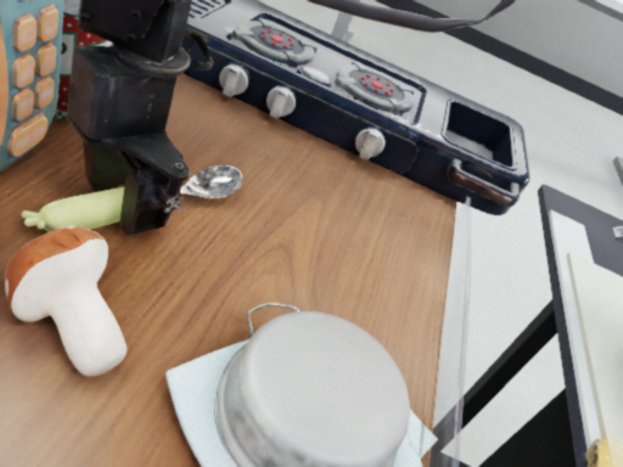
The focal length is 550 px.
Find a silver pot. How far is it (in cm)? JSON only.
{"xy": [279, 411], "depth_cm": 24.0}
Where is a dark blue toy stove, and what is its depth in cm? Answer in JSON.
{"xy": [291, 60], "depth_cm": 52.1}
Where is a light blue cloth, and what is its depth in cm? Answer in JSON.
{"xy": [191, 384], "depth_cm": 26.9}
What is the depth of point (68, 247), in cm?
26.1
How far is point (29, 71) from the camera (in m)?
0.319
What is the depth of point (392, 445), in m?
0.249
